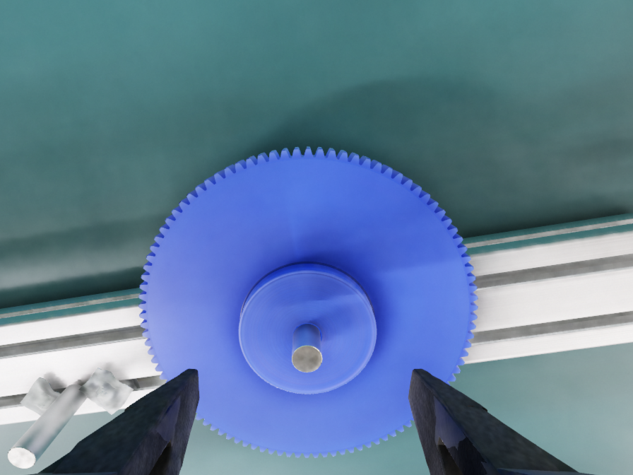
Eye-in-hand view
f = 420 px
Relative to the gripper's fingertips, the large blue gear at x=405, y=305 is positioned 0.045 m to the right, 0.013 m up and 0.045 m forward.
Right now, the spot at x=309, y=81 is 0.144 m from the gripper tips.
To be in line with the spot at x=63, y=291, the fingertips should slide 0.138 m to the left.
Depth-wise, along the approach, the spot at x=91, y=360 lies in front of the fingers by 0.068 m.
